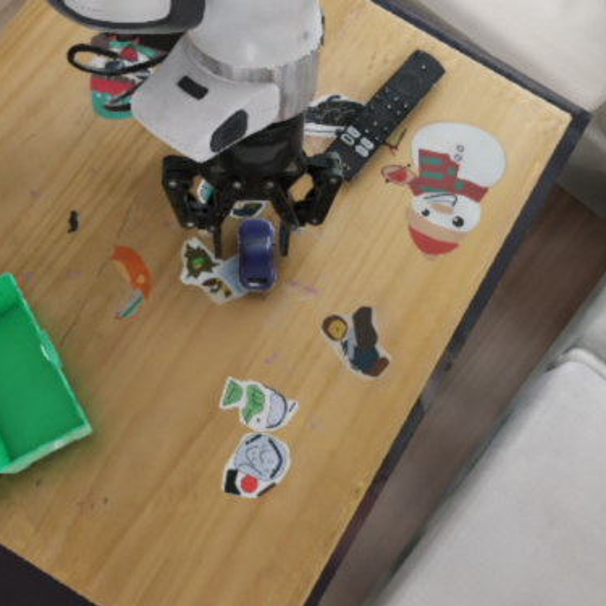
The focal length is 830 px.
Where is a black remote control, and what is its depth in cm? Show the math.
Pixel: (354, 155)
Endpoints: (368, 100), (397, 125)
Apparent size = sqrt((397 - 368)^2 + (125 - 100)^2) = 38 px
True size: about 3.7 cm
Distance from the camera = focal length * true size / apparent size = 830 * 3.7 / 38 = 80.8 cm
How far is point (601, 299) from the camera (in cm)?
141.1
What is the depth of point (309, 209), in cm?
67.4
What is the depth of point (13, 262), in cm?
71.3
